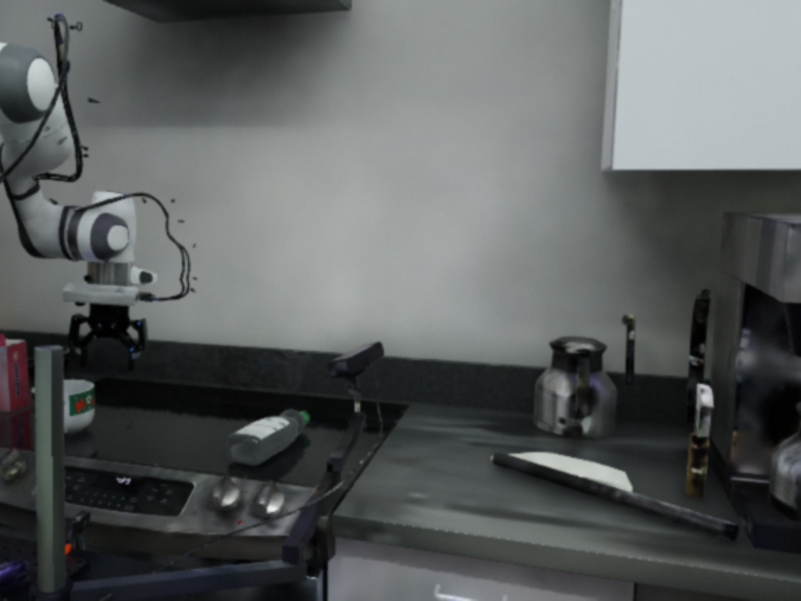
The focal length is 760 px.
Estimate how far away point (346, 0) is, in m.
1.667
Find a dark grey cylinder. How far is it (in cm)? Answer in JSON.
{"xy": [554, 477], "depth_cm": 127.5}
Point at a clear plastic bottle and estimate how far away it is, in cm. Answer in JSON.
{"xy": [267, 433], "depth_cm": 136.4}
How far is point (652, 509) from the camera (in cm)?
115.4
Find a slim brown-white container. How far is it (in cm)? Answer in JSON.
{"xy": [697, 465], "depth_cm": 122.1}
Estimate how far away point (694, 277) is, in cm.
157.6
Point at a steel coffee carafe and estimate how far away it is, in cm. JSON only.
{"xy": [563, 412], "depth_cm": 151.4}
